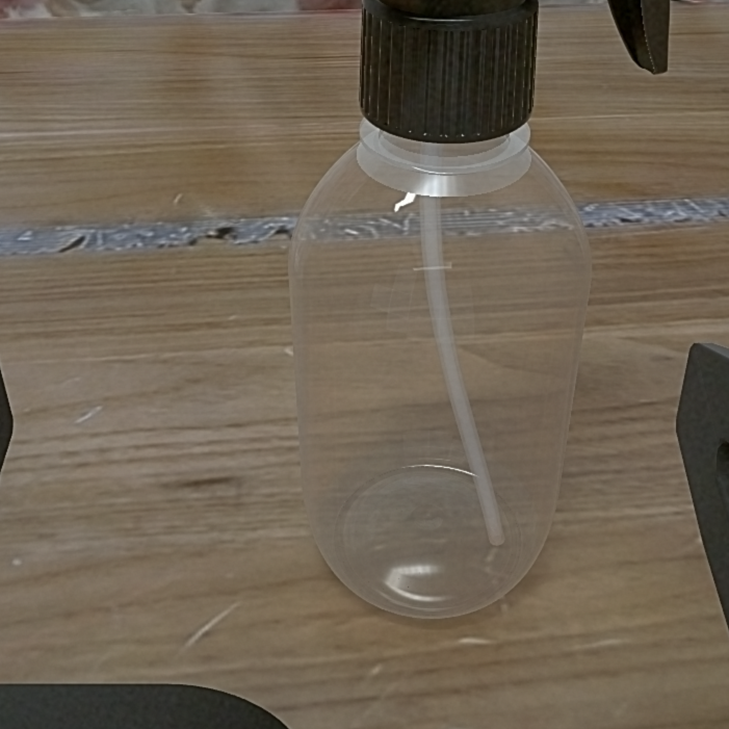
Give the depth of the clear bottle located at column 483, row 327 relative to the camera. Roughly 157 mm.
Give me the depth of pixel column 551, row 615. Roughly 221 mm.
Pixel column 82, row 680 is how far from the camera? Roughly 211 mm.
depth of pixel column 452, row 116 Roughly 146 mm.
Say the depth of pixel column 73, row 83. Roughly 478 mm.
